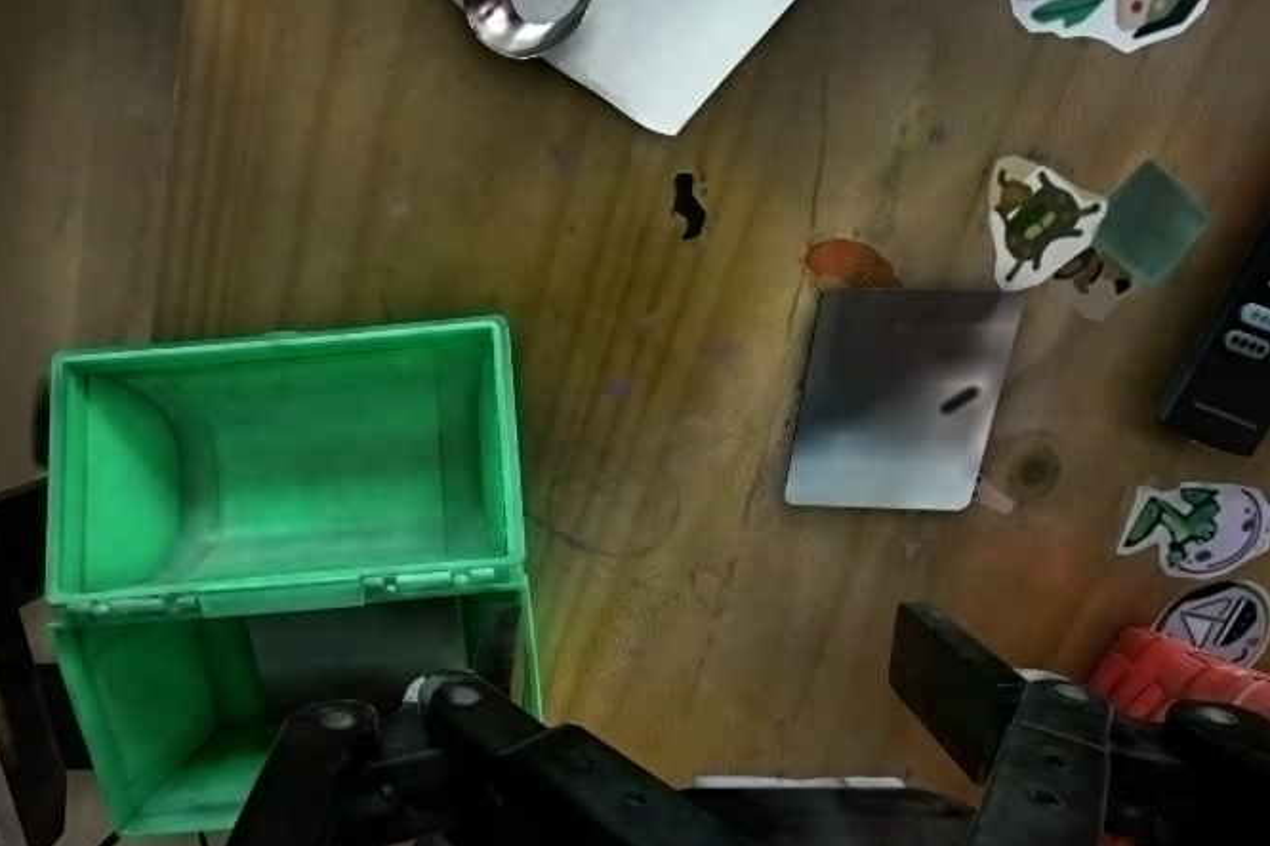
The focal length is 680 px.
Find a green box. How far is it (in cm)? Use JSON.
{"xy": [388, 503], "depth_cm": 23.8}
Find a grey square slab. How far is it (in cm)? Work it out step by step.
Position in the image: (929, 355)
Edge pixels: (883, 508), (923, 289)
Span in pixels = sqrt((923 - 883)^2 + (508 - 289)^2) = 223 px
Actual span: about 7.6 cm
Distance = focal length * actual span / span in pixels = 680 * 7.6 / 223 = 23.2 cm
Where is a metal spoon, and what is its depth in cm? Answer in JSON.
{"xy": [489, 2], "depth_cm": 19.9}
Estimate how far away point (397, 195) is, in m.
0.223
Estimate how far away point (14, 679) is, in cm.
62.6
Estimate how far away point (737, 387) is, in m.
0.242
